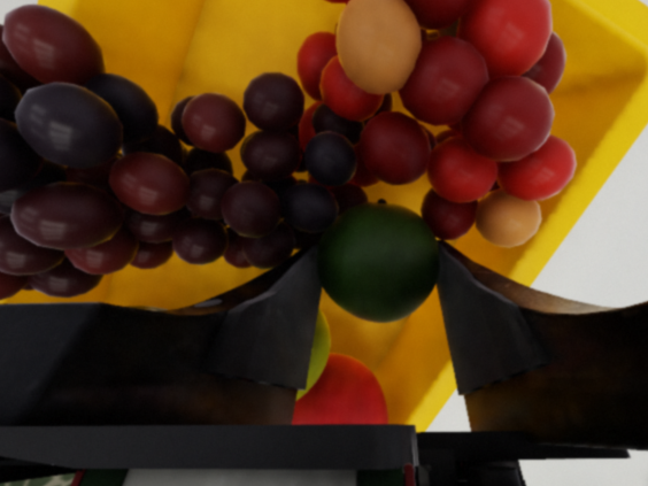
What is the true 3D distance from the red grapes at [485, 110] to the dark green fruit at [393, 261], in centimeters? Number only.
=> 6.2
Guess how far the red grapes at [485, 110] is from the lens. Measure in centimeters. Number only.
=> 7.6
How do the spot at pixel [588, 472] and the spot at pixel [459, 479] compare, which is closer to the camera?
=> spot at pixel [459, 479]
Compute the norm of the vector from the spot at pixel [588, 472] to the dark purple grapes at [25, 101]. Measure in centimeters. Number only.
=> 43.1
